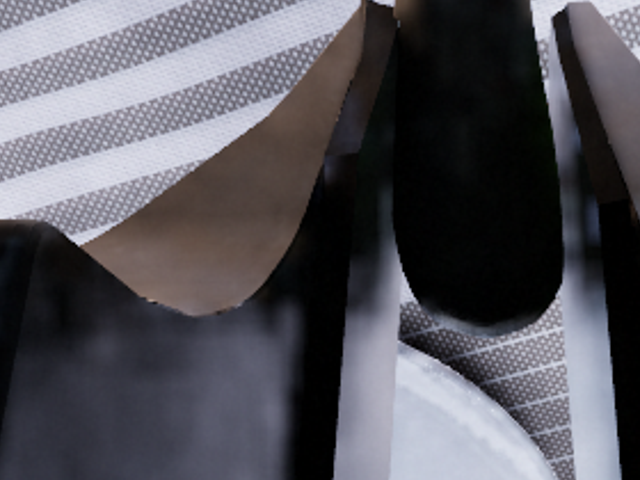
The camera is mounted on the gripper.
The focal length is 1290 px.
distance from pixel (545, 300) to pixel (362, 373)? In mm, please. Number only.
28

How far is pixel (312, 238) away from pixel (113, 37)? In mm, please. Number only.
276

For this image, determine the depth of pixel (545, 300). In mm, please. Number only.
126

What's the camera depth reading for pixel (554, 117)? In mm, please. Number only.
143

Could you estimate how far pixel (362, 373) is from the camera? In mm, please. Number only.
106

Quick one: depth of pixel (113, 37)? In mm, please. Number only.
359

